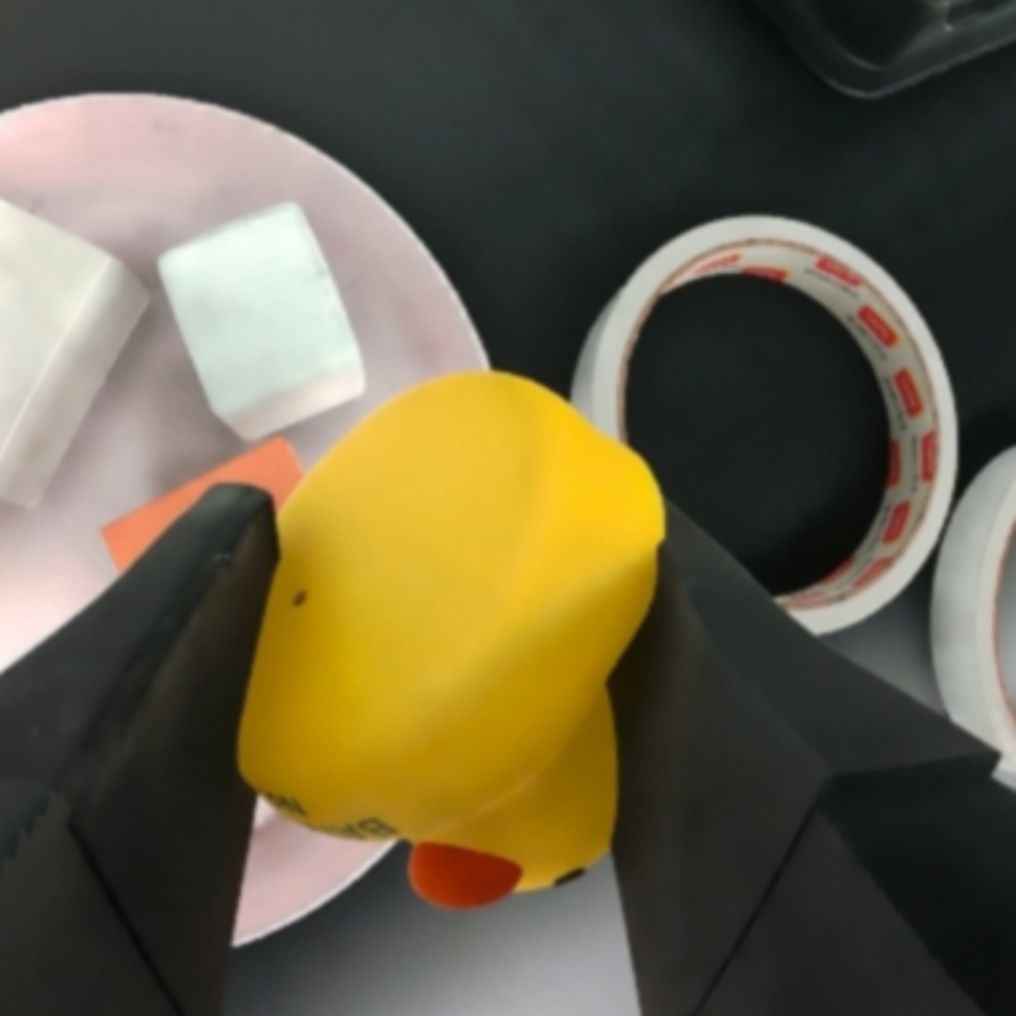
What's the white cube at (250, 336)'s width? I'd say 2.7cm.
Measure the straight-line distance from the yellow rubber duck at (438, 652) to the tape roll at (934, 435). approx 15.7cm
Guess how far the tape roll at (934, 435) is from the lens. Roughly 16.1cm from the viewpoint.
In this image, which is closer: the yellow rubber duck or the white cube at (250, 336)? That's the yellow rubber duck.
